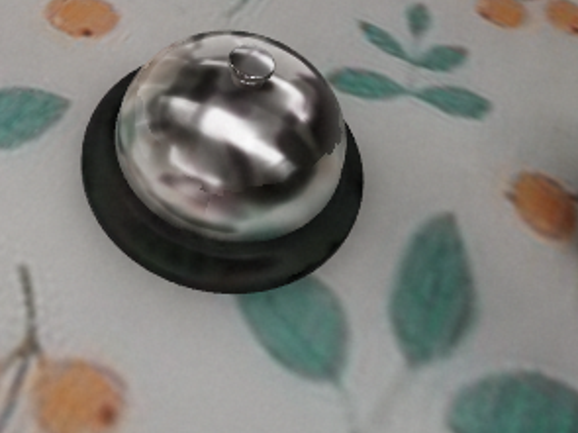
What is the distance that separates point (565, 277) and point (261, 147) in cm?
10.5

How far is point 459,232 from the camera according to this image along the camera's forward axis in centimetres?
21.4

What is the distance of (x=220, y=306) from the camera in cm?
18.5

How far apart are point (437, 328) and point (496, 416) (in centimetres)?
2.6

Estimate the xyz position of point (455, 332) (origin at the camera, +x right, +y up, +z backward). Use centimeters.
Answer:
(4.5, -3.1, -19.7)

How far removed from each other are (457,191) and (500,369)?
0.056 meters

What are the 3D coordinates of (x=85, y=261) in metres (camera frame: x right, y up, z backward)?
(-0.055, -0.012, -0.182)

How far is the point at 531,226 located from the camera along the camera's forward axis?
0.221 m

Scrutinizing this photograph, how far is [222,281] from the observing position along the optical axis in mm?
183

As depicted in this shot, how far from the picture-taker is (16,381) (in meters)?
0.164

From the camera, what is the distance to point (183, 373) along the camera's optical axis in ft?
0.572

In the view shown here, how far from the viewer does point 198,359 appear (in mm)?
177

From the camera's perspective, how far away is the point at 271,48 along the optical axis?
7.32 inches

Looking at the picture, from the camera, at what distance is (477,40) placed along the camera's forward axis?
0.260 metres

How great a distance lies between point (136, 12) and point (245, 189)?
0.319ft

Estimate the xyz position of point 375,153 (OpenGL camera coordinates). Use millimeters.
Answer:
(27, 21, -222)

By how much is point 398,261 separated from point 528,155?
2.62 inches
